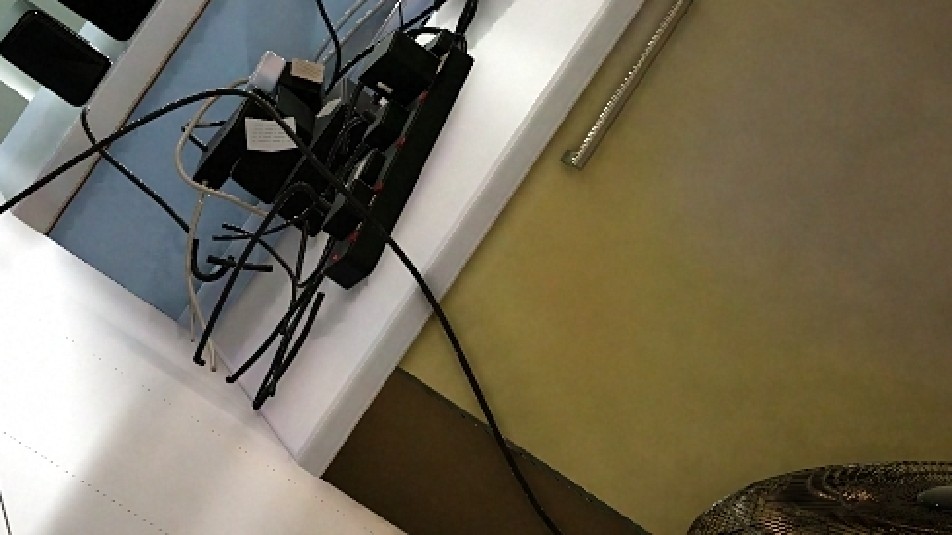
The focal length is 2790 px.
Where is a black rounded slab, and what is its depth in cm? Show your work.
Position in the image: (49, 61)
Edge pixels: (31, 77), (66, 27)
Size in the image = √((66 − 31)² + (77 − 27)²) = 61 px
Physical size ≈ 6.3 cm
Distance from the camera = focal length × physical size / size in the image = 2790 × 6.3 / 61 = 288.1 cm
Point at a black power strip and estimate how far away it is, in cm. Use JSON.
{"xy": [429, 72], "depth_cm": 264.5}
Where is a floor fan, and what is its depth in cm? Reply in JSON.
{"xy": [816, 499], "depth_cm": 225.0}
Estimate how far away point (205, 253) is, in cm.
297.3
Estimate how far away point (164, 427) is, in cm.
205.9
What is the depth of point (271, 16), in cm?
295.7
